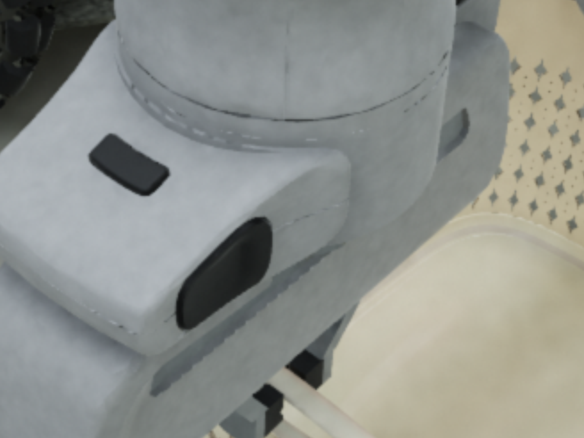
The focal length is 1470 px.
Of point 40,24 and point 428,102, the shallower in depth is point 428,102.
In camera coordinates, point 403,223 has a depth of 46.6 centimetres.
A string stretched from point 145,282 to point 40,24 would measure 55.3 centimetres.
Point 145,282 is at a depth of 34.6 centimetres.
